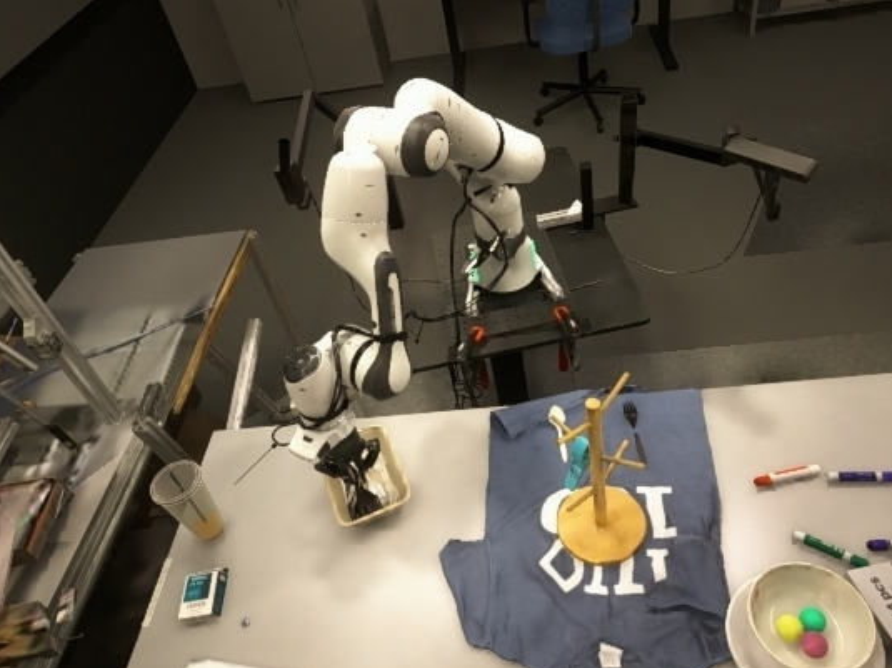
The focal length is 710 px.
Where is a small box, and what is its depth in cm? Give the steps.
Location: (209, 593)
Edge pixels: (198, 621), (208, 569)
Apparent size = √((208 − 198)² + (621 − 569)²) = 53 px
Physical size ≈ 9.4 cm
Distance = focal length × physical size / apparent size = 710 × 9.4 / 53 = 125.9 cm
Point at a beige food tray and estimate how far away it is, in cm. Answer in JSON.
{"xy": [402, 483], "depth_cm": 141.2}
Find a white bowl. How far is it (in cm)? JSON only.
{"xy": [824, 583], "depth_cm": 113.5}
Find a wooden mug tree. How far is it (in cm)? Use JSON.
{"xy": [599, 540], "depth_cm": 128.7}
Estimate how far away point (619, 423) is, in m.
1.49
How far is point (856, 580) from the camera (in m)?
1.15
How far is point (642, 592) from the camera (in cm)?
121.6
